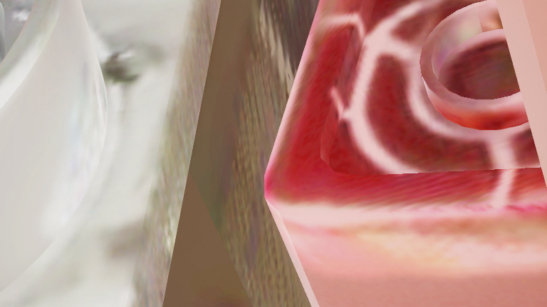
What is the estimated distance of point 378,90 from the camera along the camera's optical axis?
512mm

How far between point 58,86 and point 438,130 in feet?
0.30

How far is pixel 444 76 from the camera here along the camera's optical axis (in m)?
0.51

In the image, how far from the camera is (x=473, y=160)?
0.49 m

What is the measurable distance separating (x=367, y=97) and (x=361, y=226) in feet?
0.15

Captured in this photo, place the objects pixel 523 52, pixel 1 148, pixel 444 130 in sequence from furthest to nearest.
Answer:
1. pixel 444 130
2. pixel 1 148
3. pixel 523 52

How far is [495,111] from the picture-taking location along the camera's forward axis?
19.20 inches

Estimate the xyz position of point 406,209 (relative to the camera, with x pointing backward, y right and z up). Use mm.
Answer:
(-474, 31, -13)

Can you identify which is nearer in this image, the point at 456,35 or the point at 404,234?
the point at 404,234

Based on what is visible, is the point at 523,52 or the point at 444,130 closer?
the point at 523,52

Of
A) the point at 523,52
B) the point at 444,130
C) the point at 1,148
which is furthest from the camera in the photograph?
the point at 444,130

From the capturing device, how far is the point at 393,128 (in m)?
0.50

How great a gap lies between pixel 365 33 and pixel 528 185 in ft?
0.25

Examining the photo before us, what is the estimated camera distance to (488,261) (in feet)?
1.58

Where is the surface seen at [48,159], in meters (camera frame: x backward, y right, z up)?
(-0.483, -0.053, -0.001)

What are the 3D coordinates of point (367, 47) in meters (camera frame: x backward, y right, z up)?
(-0.523, 0.024, 0.027)

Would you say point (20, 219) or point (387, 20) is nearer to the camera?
point (20, 219)

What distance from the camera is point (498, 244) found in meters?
0.48

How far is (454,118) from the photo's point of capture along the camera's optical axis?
496 mm

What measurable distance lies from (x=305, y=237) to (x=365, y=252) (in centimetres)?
1.5

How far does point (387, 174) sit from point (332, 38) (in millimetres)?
43

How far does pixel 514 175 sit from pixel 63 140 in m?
0.11

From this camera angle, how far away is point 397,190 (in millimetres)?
479
